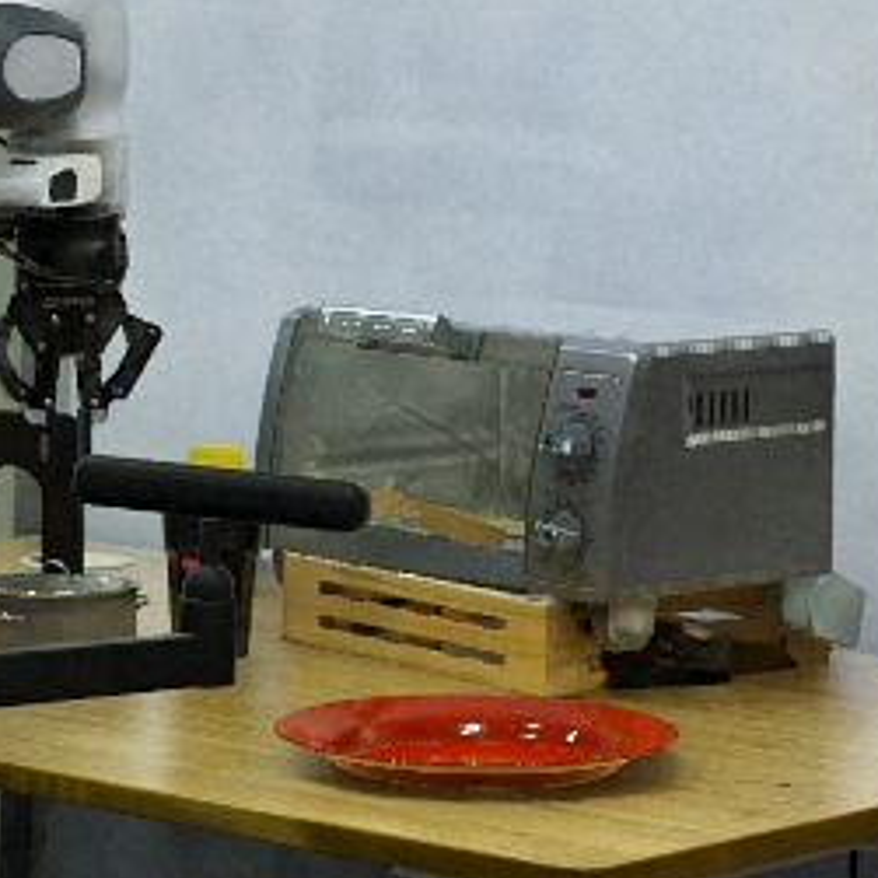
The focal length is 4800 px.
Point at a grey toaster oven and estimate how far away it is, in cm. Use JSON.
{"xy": [620, 494], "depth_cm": 327.1}
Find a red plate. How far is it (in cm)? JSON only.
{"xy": [372, 739], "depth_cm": 310.3}
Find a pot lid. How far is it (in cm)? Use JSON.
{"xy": [68, 589], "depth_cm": 335.7}
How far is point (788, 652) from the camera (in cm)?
344.7
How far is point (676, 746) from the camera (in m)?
3.13
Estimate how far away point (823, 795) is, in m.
2.97
